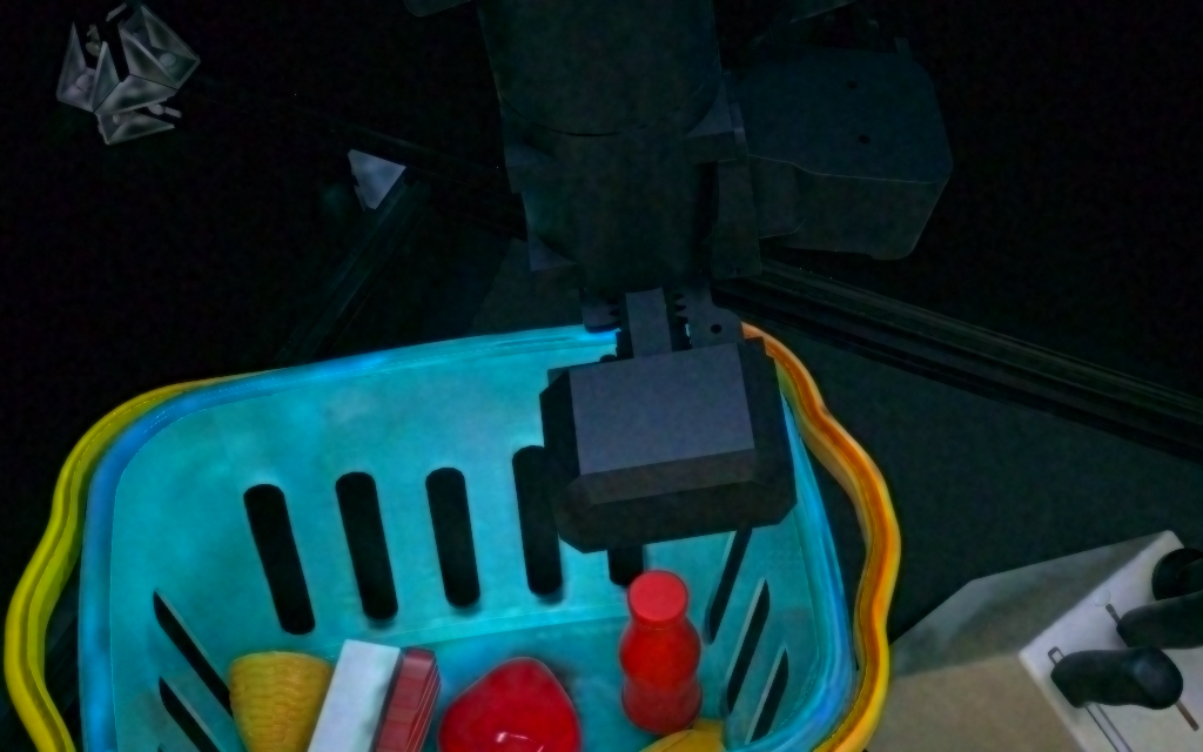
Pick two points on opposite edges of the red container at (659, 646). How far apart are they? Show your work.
True size ≈ 2.9 cm
Edges: (619, 653), (701, 651)
Size in pixels = √((701 − 619)² + (653 − 651)²) = 82 px
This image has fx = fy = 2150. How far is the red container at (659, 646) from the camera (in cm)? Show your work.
Depth = focal length × true size ÷ size in pixels = 2150 × 2.9 ÷ 82 = 76.0 cm
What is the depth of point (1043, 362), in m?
0.869
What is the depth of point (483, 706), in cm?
77.3
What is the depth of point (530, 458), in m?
0.871
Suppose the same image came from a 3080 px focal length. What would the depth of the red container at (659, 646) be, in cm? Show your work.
Depth = focal length × true size ÷ size in pixels = 3080 × 2.9 ÷ 82 = 108.9 cm
